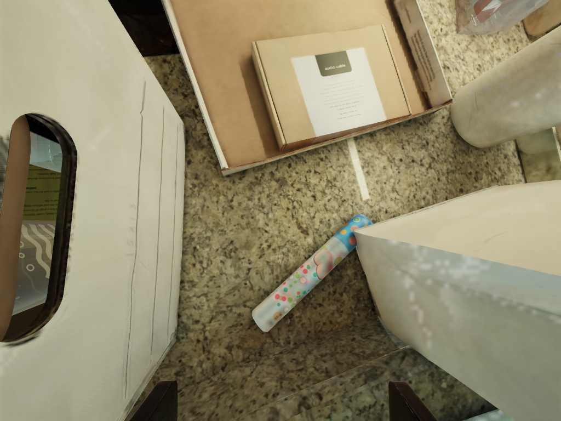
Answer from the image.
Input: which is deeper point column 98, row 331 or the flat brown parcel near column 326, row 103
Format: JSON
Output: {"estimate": "flat brown parcel near column 326, row 103"}
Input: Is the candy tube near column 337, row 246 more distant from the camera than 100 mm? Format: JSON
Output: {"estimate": true}
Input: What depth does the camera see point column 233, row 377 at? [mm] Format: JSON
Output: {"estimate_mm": 267}
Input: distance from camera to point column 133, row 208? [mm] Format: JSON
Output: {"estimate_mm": 165}
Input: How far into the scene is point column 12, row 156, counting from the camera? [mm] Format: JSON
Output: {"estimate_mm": 85}
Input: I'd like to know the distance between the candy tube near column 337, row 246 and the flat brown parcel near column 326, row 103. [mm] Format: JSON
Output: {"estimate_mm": 220}
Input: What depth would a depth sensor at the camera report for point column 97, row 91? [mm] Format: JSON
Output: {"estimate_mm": 126}
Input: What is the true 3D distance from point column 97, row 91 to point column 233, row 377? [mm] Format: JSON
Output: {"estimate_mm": 336}
